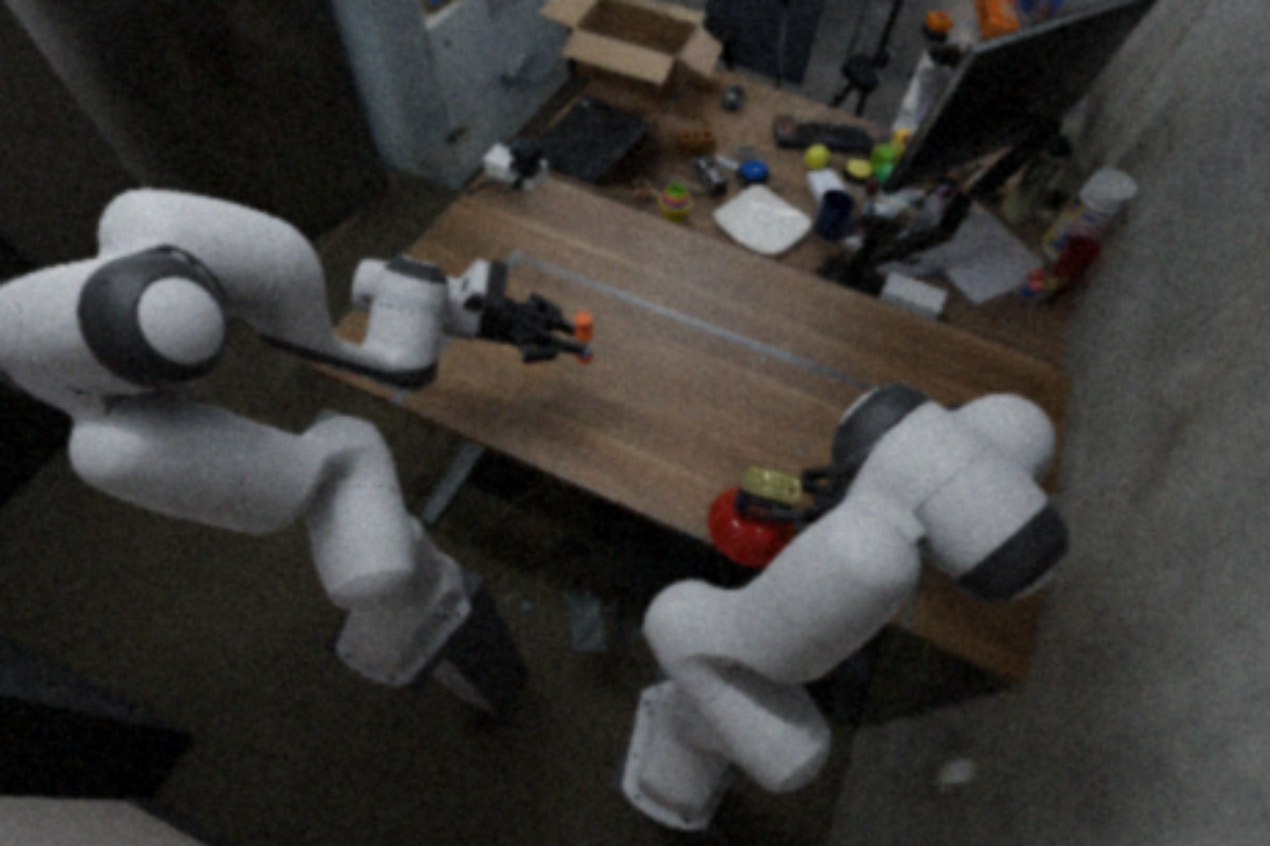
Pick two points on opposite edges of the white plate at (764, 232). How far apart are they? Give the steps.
Physical span ≈ 19.9 cm
Edge pixels: (732, 201), (793, 242)
Span in pixels = √((793 − 732)² + (242 − 201)²) = 73 px
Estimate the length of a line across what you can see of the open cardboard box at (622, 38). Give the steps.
Physical span ≈ 50.7 cm
Edge pixels: (540, 15), (716, 65)
Span in pixels = √((716 − 540)² + (65 − 15)²) = 183 px
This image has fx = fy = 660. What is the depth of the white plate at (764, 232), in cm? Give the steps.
Depth = focal length × physical span ÷ span in pixels = 660 × 19.9 ÷ 73 = 179.9 cm
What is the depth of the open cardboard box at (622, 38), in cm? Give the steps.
Depth = focal length × physical span ÷ span in pixels = 660 × 50.7 ÷ 183 = 182.9 cm
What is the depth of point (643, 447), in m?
1.29
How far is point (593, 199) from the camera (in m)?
1.62
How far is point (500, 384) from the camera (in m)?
1.34
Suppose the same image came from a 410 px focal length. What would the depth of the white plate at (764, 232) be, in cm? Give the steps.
Depth = focal length × physical span ÷ span in pixels = 410 × 19.9 ÷ 73 = 111.8 cm
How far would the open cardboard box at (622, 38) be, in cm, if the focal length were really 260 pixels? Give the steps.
Depth = focal length × physical span ÷ span in pixels = 260 × 50.7 ÷ 183 = 72.0 cm
